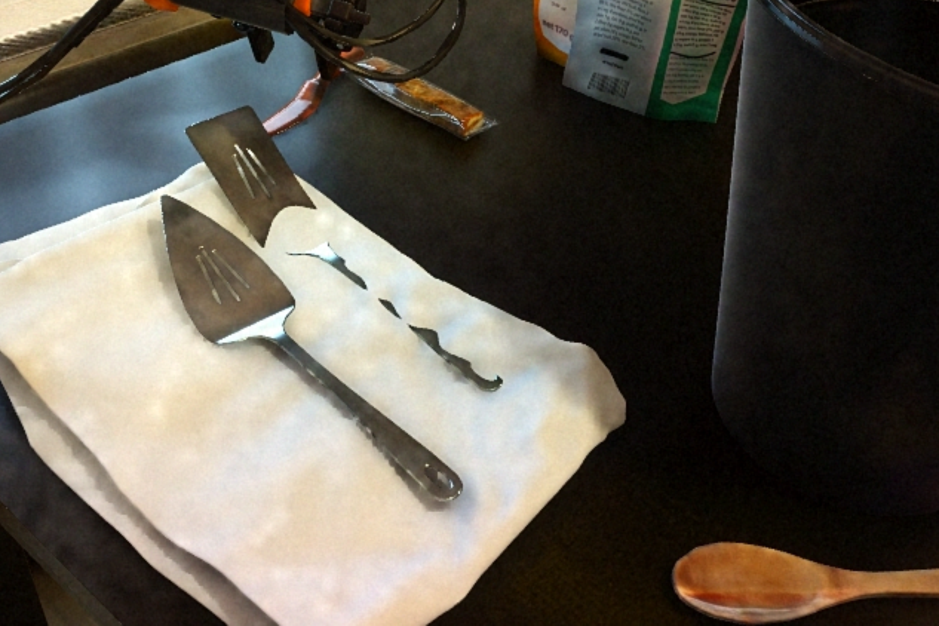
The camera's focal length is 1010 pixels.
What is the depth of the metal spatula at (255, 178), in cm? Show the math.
Physical size ≈ 8.0 cm
Endpoints: (215, 115), (278, 213)
Size in the image = √((278 - 215)² + (213 - 115)²) = 117 px
Distance = focal length × physical size / size in the image = 1010 × 8.0 / 117 = 69.1 cm
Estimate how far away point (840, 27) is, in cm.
58.4
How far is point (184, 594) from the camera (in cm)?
48.3
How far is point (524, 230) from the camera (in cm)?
73.8
